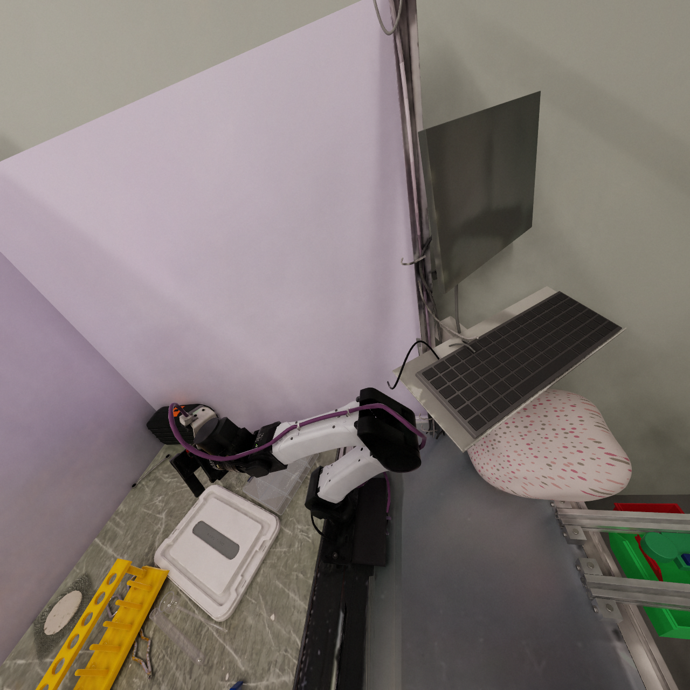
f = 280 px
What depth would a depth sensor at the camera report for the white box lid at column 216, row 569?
Around 653 millimetres.
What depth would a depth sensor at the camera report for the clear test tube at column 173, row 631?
Around 579 millimetres.
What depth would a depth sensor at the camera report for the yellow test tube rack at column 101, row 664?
Around 564 millimetres.
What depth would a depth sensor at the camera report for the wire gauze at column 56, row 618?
Around 664 millimetres.
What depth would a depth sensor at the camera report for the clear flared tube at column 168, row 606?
Around 607 millimetres.
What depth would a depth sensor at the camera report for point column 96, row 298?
Around 754 millimetres.
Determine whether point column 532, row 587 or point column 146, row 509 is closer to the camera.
Point column 532, row 587.
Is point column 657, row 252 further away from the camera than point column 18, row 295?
No.
